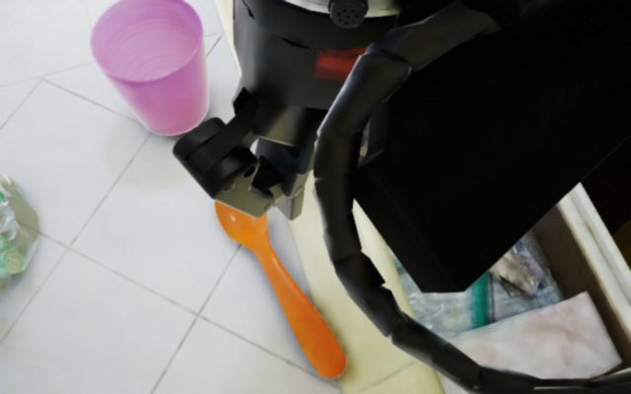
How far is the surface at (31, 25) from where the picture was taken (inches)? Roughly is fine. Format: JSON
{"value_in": 21}
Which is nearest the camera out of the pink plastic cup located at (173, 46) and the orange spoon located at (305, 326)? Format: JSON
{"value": "orange spoon"}
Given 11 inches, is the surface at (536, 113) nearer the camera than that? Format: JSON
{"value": true}
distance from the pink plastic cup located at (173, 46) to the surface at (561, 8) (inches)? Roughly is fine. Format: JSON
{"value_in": 14}
